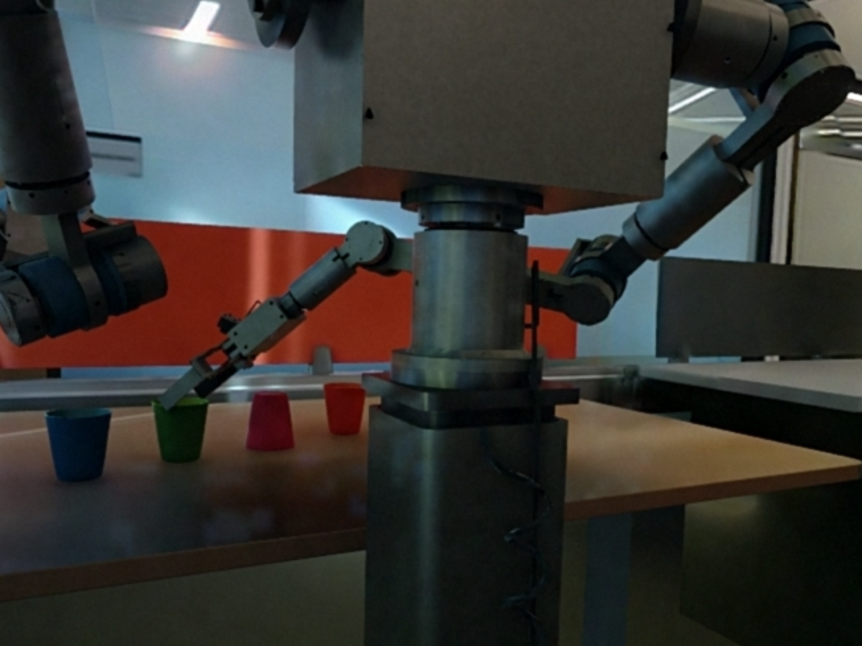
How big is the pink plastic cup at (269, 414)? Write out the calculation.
Actual span ~ 9.5 cm
Edge pixels: (269, 391), (269, 451)
Apparent span = 451 - 391 = 60 px
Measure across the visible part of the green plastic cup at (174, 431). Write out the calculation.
Actual span ~ 6.5 cm
Edge pixels: (156, 433), (204, 428)
Apparent span = sqrt((204 - 156)**2 + (433 - 428)**2) = 48 px
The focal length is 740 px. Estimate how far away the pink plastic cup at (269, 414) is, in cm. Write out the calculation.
Depth = focal length * actual span / apparent span = 740 * 9.5 / 60 = 117.2 cm
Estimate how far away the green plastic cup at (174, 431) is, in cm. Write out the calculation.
Depth = focal length * actual span / apparent span = 740 * 6.5 / 48 = 100.2 cm
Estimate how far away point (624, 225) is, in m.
0.930
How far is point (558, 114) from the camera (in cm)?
57.4
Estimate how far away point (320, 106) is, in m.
0.588
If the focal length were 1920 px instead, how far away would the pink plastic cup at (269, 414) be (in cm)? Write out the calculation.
Depth = focal length * actual span / apparent span = 1920 * 9.5 / 60 = 304.0 cm
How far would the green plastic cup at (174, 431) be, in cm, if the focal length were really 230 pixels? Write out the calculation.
Depth = focal length * actual span / apparent span = 230 * 6.5 / 48 = 31.1 cm
